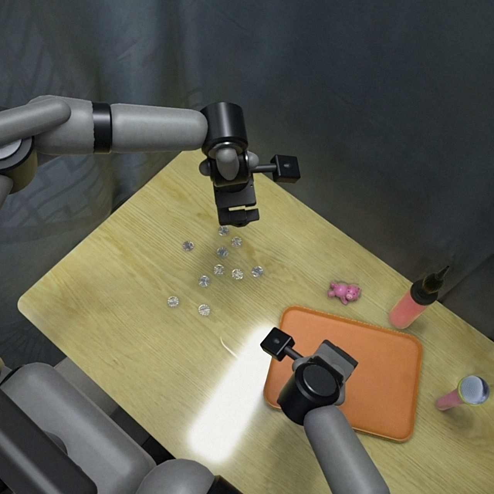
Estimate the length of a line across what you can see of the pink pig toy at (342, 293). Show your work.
Real span ≈ 6.4 cm
Endpoints: (327, 290), (357, 296)
Span in the image = sqrt((357 - 327)^2 + (296 - 290)^2) = 31 px
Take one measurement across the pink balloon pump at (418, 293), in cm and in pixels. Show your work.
Real span ≈ 4.8 cm
Endpoints: (411, 286), (430, 305)
Span in the image = sqrt((430 - 411)^2 + (305 - 286)^2) = 27 px
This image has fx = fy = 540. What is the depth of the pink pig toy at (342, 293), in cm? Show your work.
Depth = focal length * real span / span in the image = 540 * 6.4 / 31 = 111.5 cm
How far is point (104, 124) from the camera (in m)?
0.651
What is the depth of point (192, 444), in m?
1.028
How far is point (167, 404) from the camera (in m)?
1.058
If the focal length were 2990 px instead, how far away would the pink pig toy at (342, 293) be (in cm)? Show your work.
Depth = focal length * real span / span in the image = 2990 * 6.4 / 31 = 617.3 cm
